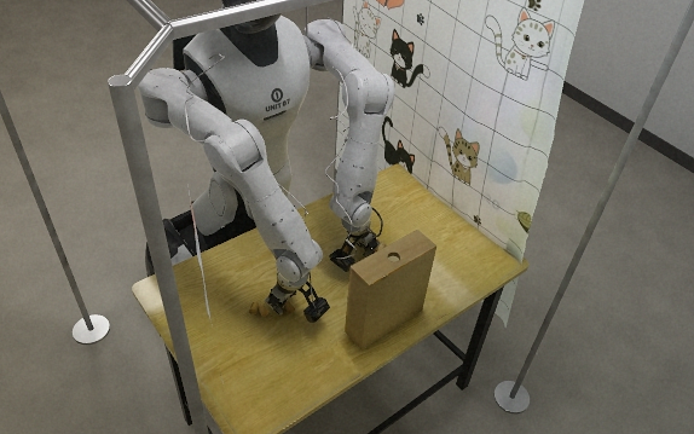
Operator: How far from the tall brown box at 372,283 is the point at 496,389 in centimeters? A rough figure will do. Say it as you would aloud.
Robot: One hundred nineteen centimetres.
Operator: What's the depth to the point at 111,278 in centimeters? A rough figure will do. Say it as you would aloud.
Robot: Two hundred seventy-one centimetres.
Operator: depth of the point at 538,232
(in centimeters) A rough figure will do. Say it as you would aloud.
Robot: Three hundred six centimetres.
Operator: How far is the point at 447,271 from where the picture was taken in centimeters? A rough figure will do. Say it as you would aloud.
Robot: One hundred eighty-four centimetres.
